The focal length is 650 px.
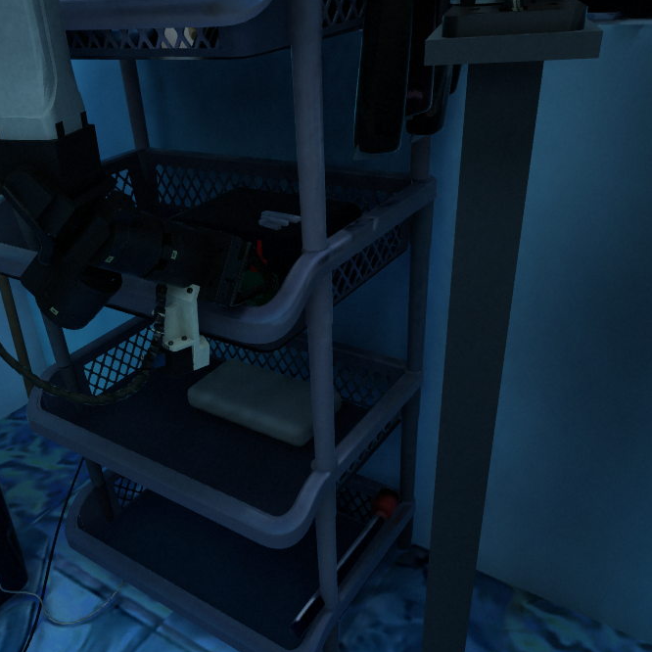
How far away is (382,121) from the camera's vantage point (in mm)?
631

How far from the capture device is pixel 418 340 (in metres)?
0.982

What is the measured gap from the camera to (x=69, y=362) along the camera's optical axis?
1.063 meters

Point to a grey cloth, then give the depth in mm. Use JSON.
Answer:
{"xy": [252, 401], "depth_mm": 1049}

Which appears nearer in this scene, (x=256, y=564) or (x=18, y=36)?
(x=18, y=36)

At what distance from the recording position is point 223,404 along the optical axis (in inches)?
41.48

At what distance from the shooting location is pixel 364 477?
119.9 centimetres

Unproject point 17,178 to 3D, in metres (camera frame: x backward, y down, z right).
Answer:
(-0.494, -0.114, -0.239)

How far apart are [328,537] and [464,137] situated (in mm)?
592

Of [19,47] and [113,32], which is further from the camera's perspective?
[113,32]

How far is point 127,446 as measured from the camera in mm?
1015

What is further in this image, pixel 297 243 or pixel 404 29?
pixel 297 243

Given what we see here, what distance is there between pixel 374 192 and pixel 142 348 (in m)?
0.555

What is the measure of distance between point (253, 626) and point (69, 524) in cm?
40.1

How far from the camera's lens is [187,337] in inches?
24.75

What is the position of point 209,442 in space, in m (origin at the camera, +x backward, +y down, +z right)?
(-1.021, 0.186, -0.186)

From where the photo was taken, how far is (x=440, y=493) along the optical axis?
0.598m

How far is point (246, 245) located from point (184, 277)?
0.067 m
